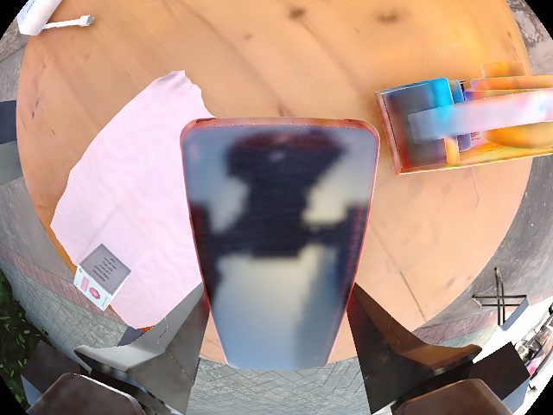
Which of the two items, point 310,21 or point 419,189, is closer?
point 310,21

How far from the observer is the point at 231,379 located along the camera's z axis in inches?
44.63

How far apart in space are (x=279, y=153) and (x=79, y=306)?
1.80m

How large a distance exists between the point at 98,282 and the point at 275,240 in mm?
185

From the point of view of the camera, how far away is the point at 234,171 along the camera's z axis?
8.0 centimetres

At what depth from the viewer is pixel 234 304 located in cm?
10.7

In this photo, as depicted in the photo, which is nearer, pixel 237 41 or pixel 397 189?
pixel 237 41

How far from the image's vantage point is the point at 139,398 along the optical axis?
0.05 m

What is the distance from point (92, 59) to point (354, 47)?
0.729 feet

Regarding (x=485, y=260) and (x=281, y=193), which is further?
(x=485, y=260)

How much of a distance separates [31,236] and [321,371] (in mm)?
2155

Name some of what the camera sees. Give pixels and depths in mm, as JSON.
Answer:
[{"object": "red cased phone", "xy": [254, 181], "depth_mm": 81}, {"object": "small white box", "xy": [109, 273], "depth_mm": 169}]

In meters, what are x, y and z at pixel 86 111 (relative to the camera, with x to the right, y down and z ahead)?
(-0.172, -0.087, 0.137)

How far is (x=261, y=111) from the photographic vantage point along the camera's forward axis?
0.14m

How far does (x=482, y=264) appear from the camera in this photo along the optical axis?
20.1cm

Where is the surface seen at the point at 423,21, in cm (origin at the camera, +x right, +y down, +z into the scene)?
(12.2, -15.4, 10.9)

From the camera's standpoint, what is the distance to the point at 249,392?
1192 mm

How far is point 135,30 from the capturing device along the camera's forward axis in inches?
4.48
